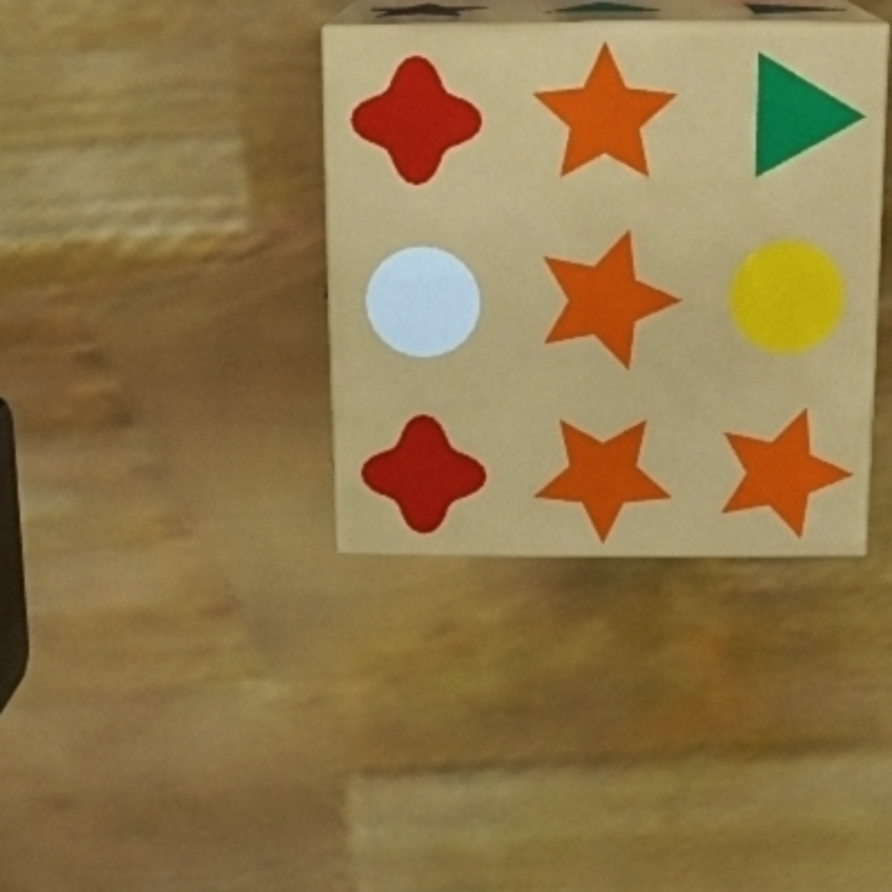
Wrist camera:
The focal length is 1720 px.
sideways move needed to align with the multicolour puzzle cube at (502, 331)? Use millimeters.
11 millimeters to the left to line up with the multicolour puzzle cube at (502, 331).
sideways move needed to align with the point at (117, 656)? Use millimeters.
69 millimeters to the left to line up with the point at (117, 656).
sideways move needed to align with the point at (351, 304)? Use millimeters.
26 millimeters to the left to line up with the point at (351, 304).
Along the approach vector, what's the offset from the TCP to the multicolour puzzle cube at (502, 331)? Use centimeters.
The multicolour puzzle cube at (502, 331) is 4.0 centimeters ahead.
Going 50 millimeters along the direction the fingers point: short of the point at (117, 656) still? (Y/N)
Y.
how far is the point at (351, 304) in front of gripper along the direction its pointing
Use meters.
0.040 meters along the approach axis.
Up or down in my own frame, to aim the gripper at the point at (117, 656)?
To aim directly at the point at (117, 656), the end effector must shift, in its own frame, down.
